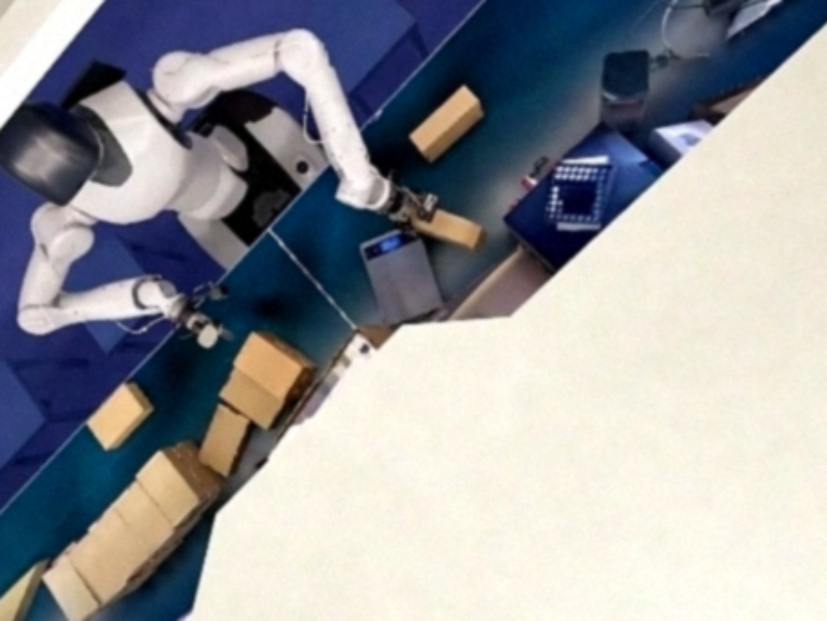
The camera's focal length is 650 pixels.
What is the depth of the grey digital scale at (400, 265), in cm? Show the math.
True size ≈ 24.9 cm
Edge pixels: (386, 233), (416, 316)
Apparent size = √((416 - 386)² + (316 - 233)²) = 88 px
Distance from the camera = focal length × true size / apparent size = 650 × 24.9 / 88 = 183.9 cm
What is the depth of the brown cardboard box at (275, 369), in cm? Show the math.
True size ≈ 19.3 cm
Edge pixels: (243, 346), (298, 385)
Apparent size = √((298 - 243)² + (385 - 346)²) = 67 px
Distance from the camera = focal length × true size / apparent size = 650 × 19.3 / 67 = 187.2 cm
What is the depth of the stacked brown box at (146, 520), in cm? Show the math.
True size ≈ 19.5 cm
Edge pixels: (121, 496), (169, 542)
Apparent size = √((169 - 121)² + (542 - 496)²) = 66 px
Distance from the camera = focal length × true size / apparent size = 650 × 19.5 / 66 = 192.0 cm
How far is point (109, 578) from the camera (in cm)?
188.2
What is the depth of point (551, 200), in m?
1.56
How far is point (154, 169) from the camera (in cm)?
151.1
